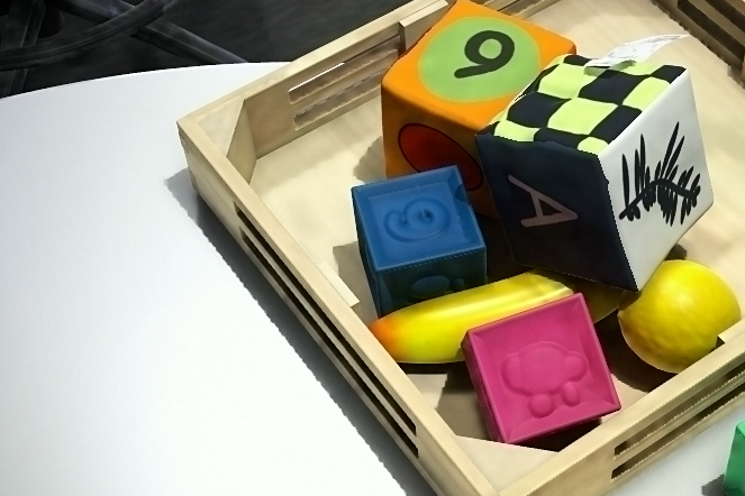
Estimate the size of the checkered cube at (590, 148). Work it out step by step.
True size ~ 11.3 cm
Opposite edges: (577, 55), (611, 285)
Apparent size = sqrt((611 - 577)**2 + (285 - 55)**2) = 232 px
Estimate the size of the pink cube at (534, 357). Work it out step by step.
True size ~ 5.4 cm
Opposite edges: (519, 312), (558, 430)
Apparent size = sqrt((558 - 519)**2 + (430 - 312)**2) = 124 px
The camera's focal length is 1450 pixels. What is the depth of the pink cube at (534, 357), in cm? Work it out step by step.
Distance from the camera = focal length * true size / apparent size = 1450 * 5.4 / 124 = 63.1 cm
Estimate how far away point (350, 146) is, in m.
0.799
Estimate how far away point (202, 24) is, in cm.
194.7
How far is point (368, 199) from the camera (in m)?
0.710
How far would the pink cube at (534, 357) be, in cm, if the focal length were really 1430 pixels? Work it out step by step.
Distance from the camera = focal length * true size / apparent size = 1430 * 5.4 / 124 = 62.3 cm
